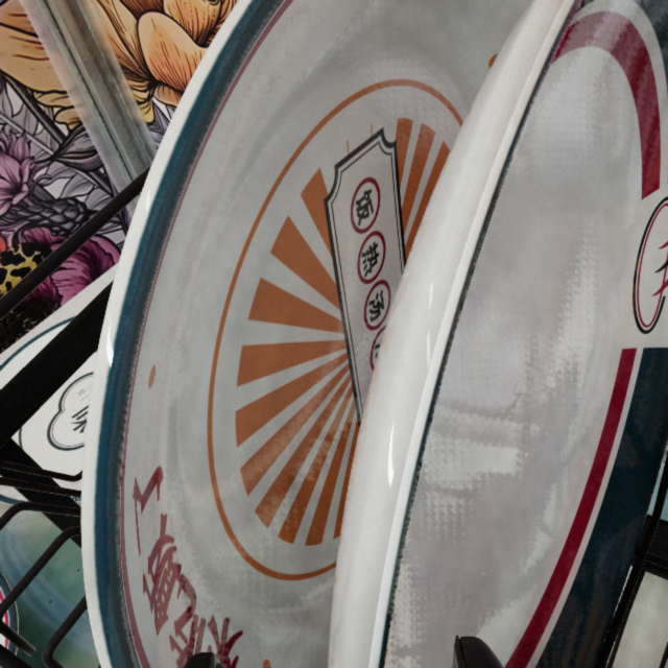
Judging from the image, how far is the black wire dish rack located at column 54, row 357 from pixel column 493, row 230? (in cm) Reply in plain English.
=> Approximately 20.4 centimeters.
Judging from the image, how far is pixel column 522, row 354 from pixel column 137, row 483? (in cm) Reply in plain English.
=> Approximately 8.8 centimeters.
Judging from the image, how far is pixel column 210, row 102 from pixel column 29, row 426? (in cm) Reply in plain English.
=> Approximately 56.7 centimeters.
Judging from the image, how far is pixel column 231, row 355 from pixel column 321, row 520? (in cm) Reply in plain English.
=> Approximately 6.7 centimeters.
